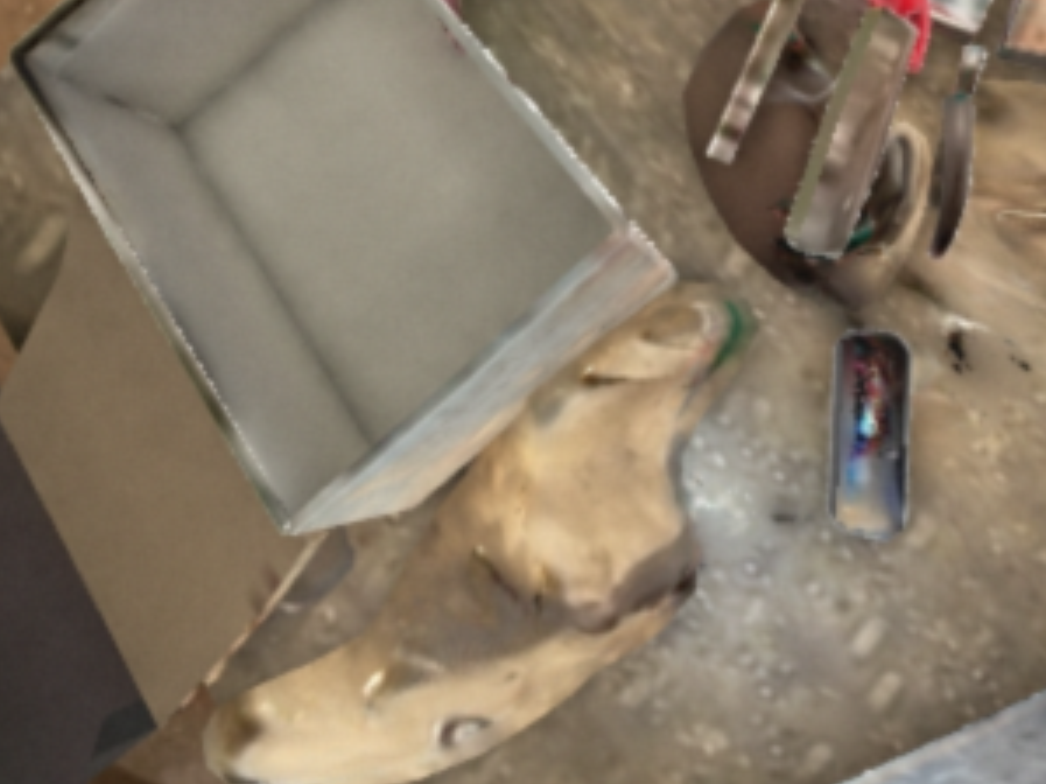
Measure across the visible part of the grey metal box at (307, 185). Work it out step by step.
Physical size ≈ 20.4 cm
Endpoints: (154, 318), (478, 39)
Apparent size = √((478 − 154)² + (318 − 39)²) = 428 px
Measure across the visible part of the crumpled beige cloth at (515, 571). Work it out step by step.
Physical size ≈ 12.5 cm
Endpoints: (444, 501), (608, 663)
Apparent size = √((608 − 444)² + (663 − 501)²) = 231 px
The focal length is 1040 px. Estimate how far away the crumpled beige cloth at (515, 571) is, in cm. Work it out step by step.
Depth = focal length × physical size / apparent size = 1040 × 12.5 / 231 = 56.3 cm
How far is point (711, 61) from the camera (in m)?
0.598
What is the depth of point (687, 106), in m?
0.604
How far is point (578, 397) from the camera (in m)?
0.535
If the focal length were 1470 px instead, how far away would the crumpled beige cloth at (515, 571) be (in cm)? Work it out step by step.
Depth = focal length × physical size / apparent size = 1470 × 12.5 / 231 = 79.5 cm
